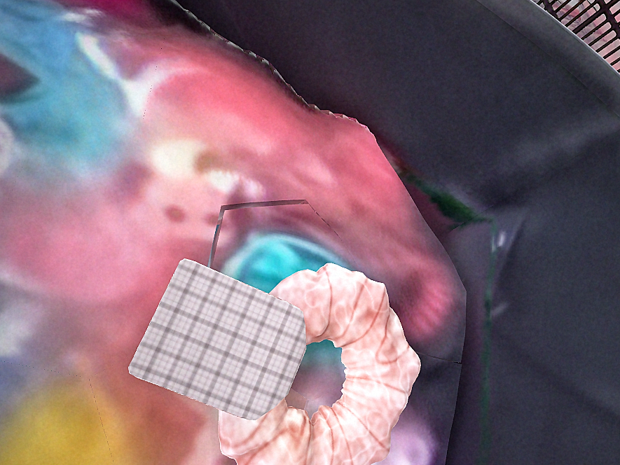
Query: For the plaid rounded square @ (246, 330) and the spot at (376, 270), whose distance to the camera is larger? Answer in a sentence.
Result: The spot at (376, 270) is the farther one.
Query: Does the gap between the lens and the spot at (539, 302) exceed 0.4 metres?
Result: no
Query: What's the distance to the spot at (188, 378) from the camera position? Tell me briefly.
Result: 0.158 metres from the camera.
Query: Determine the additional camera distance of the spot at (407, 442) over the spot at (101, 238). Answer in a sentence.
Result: It's 0.036 metres deeper.
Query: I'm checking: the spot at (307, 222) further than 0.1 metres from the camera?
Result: yes
